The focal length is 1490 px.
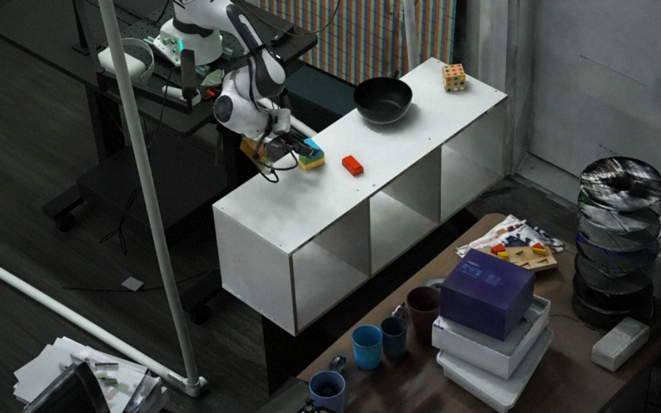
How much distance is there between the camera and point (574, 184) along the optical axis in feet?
17.38

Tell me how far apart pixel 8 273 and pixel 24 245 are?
181mm

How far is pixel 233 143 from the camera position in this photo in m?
4.62

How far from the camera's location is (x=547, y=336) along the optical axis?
144.19 inches

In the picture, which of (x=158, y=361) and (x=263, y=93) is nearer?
(x=263, y=93)

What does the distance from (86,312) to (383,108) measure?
1312 mm

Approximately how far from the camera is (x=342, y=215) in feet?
13.16

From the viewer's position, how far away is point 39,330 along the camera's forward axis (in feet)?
16.11

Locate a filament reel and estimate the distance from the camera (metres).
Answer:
(613, 259), 3.654 metres

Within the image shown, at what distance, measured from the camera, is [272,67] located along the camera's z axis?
12.735ft

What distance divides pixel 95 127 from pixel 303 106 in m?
0.80

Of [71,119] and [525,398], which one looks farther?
[71,119]

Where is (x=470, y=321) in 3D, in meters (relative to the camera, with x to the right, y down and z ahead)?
(0.335, 0.275, 3.570)

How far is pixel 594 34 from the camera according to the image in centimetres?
486.5

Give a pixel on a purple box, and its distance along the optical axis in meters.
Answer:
(502,286), 3.538 meters

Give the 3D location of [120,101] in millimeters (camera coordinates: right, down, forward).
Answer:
(-626, -313, 4438)

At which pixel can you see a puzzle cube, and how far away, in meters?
[448,79], 4.370 meters

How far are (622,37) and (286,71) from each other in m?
1.59

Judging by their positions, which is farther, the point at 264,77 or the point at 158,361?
the point at 158,361

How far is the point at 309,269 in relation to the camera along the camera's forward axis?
14.083ft
